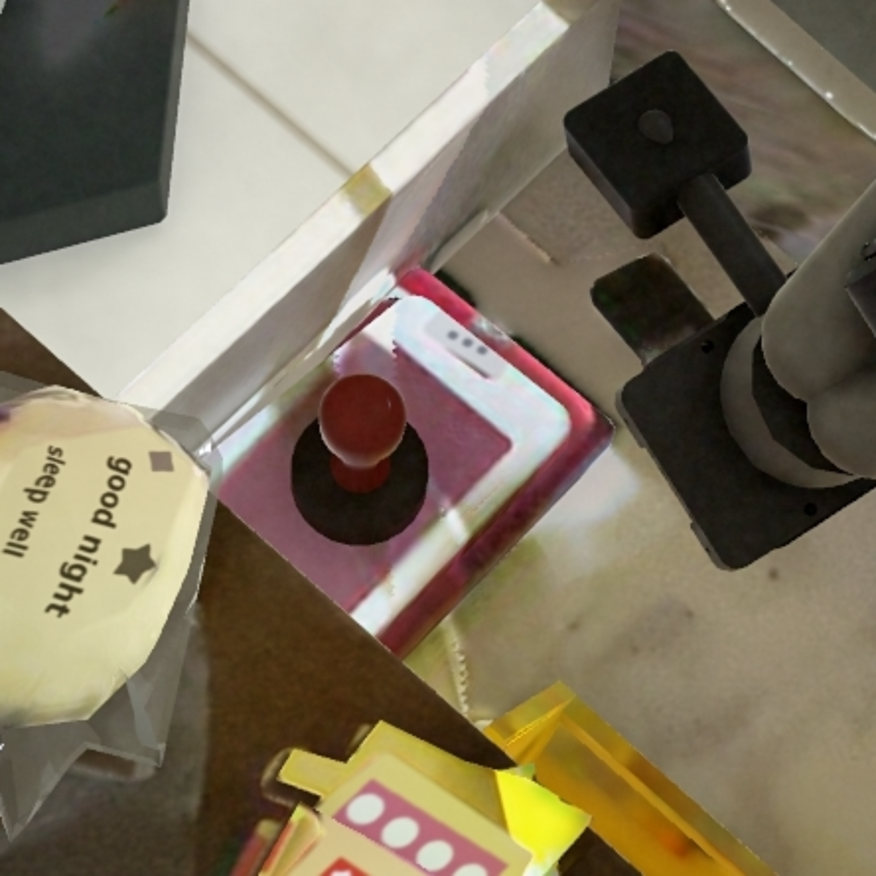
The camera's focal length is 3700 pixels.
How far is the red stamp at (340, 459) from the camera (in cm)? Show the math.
True size ≈ 4.3 cm
Edges: (292, 459), (428, 459)
Size in the image = 428 - 292 = 136 px
Distance = focal length × true size / size in the image = 3700 × 4.3 / 136 = 117.0 cm
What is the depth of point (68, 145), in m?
1.524
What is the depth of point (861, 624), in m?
1.218
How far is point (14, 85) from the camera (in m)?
1.531
